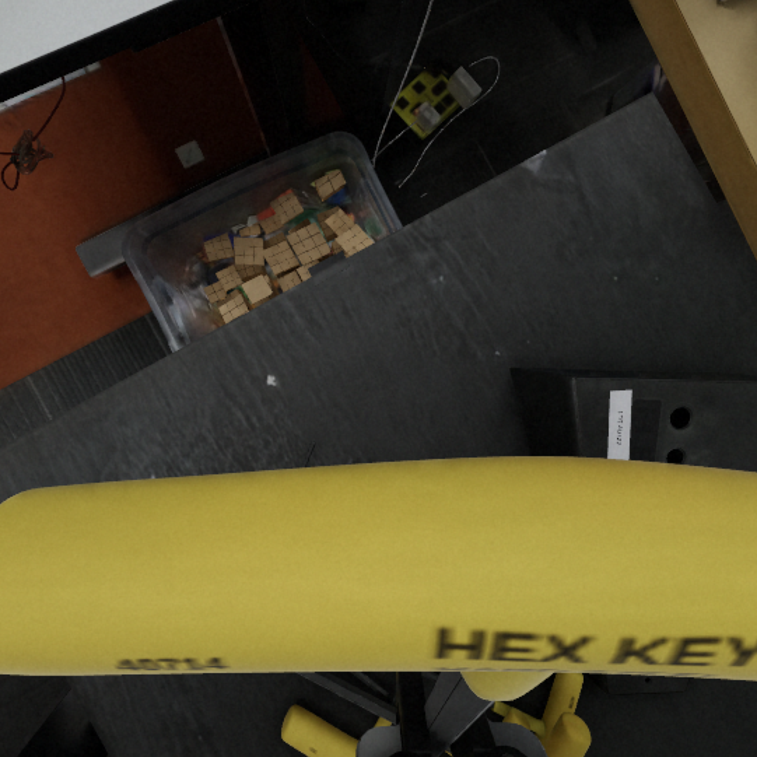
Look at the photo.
What side-to-side motion aligns the claw with the medium yellow hex key at [328, 747]? Tell me briefly. -> Looks like 4.2 centimetres left.
How much up-down offset separates the medium yellow hex key at [328, 747] from the TCP's approach line in the tool frame? Tell me briefly. -> Nudge it 11.7 centimetres down.
Going 20 centimetres along the direction the fingers point: short of the medium yellow hex key at [328, 747] still? -> No
